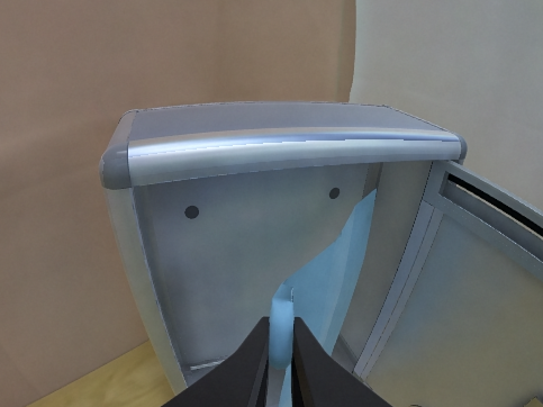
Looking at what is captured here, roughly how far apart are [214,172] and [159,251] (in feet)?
0.420

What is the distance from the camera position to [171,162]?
0.101 meters

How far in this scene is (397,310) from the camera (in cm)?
20.7

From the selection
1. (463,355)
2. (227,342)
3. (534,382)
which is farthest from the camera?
(227,342)

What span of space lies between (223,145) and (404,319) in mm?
187

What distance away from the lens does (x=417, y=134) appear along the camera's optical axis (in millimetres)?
141

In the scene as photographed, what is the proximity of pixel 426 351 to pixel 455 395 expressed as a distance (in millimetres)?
43

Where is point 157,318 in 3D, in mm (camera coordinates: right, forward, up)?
(-55, 132, -55)

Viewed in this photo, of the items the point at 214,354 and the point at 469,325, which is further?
the point at 214,354

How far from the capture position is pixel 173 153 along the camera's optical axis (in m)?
0.101

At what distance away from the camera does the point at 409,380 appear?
0.658 ft

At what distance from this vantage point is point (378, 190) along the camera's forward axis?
24.7cm

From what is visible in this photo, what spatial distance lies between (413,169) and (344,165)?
0.178 ft

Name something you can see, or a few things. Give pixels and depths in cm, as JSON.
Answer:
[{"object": "light blue sheet", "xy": [316, 295], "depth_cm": 12.7}]

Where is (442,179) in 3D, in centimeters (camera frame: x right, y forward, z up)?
(9.9, 15.7, 1.5)

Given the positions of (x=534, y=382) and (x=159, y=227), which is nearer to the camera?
(x=534, y=382)

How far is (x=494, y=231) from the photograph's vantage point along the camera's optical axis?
13.0 centimetres

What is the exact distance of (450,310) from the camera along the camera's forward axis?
16.3 centimetres
